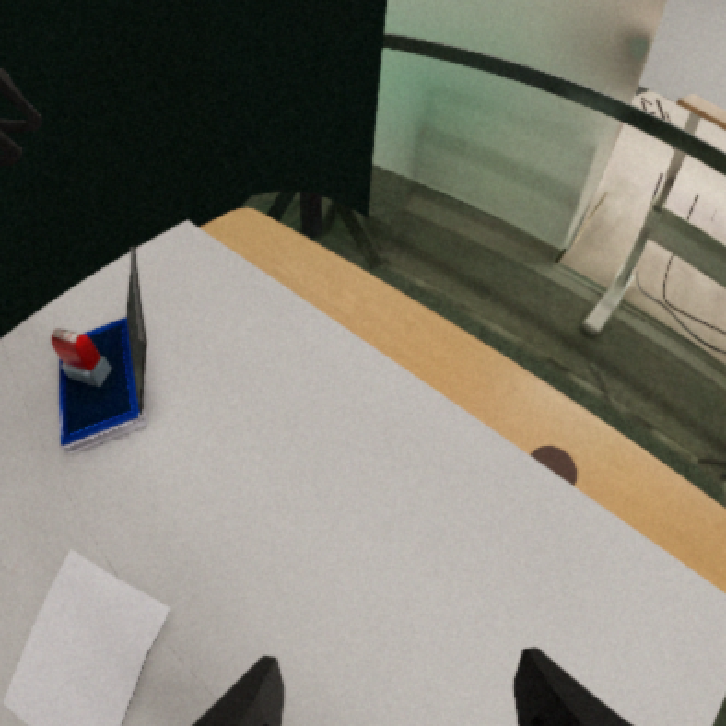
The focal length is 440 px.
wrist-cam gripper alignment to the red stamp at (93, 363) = Left 10.5in and up 0.4in.
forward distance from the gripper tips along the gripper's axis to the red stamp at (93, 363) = 10.5in.
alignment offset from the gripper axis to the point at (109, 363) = Left 10.5in and up 0.1in.
